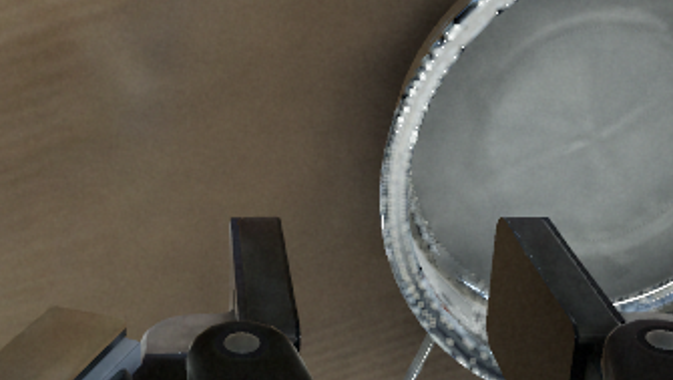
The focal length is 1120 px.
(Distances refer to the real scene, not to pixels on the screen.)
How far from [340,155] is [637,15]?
6.8 centimetres

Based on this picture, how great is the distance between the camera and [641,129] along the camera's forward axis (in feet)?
0.817

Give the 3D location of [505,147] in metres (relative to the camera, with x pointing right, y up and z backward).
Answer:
(0.036, 0.009, -0.247)

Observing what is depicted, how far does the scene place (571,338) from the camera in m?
0.139

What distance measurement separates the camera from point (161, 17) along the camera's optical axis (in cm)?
23.1

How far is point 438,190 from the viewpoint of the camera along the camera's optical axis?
0.250 metres

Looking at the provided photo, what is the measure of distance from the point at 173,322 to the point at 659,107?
14.4cm

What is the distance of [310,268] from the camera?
0.255m

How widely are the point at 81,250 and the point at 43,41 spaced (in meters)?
0.048

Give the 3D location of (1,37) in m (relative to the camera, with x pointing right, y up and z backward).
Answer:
(-0.070, 0.032, -0.229)

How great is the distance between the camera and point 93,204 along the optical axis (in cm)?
24.4

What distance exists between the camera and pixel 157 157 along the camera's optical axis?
0.794 ft

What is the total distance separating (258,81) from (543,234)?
92 millimetres

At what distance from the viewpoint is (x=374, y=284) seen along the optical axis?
0.846 feet

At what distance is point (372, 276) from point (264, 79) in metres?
0.053

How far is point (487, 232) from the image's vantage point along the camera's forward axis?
25.5 cm

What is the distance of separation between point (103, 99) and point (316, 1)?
49 millimetres

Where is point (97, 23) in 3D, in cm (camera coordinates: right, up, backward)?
(-5.0, 3.5, -23.0)
